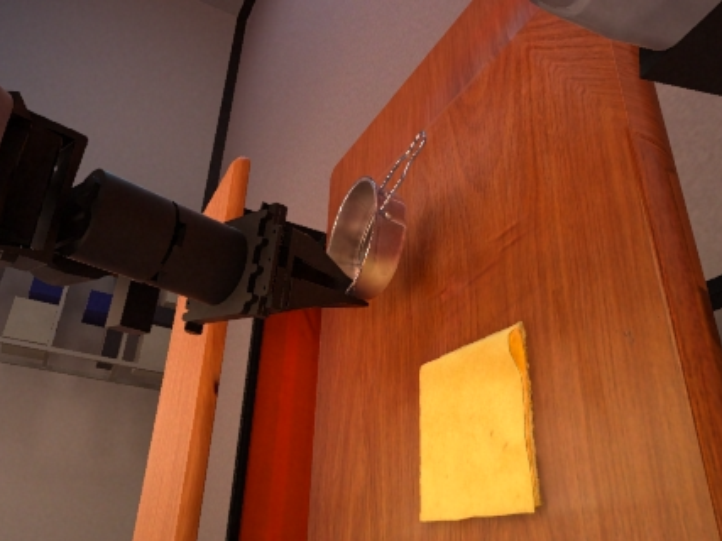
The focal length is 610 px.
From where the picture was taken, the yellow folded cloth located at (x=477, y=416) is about 0.37 m away.
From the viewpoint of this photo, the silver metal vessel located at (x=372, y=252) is 0.43 m away.
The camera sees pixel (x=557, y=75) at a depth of 0.39 m.
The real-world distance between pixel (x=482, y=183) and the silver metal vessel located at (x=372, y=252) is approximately 0.09 m.
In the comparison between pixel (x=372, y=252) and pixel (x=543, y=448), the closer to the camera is pixel (x=543, y=448).
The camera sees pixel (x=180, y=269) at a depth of 0.38 m.
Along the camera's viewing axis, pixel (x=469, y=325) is 0.41 m out.
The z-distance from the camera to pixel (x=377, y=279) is 0.44 m.
